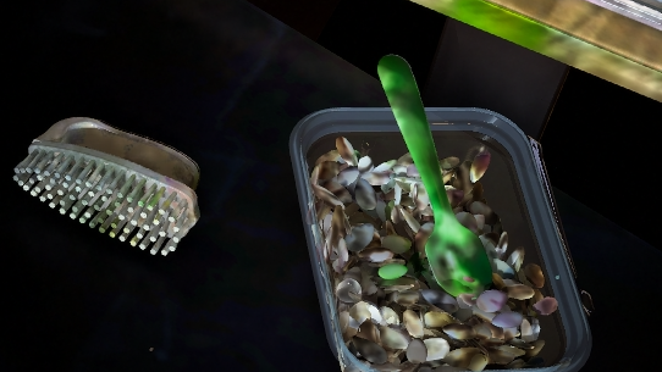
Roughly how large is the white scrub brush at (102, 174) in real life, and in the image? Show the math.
True span ≈ 10.5 cm
Edge pixels: (31, 143), (199, 217)
Span in the image = √((199 - 31)² + (217 - 143)²) = 184 px
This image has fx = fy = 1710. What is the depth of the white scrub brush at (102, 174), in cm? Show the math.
Depth = focal length × true span / span in the image = 1710 × 10.5 / 184 = 97.6 cm
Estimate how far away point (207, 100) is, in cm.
105.0
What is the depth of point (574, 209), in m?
1.038
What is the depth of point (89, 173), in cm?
96.3
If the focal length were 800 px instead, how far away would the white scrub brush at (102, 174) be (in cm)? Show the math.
Depth = focal length × true span / span in the image = 800 × 10.5 / 184 = 45.7 cm
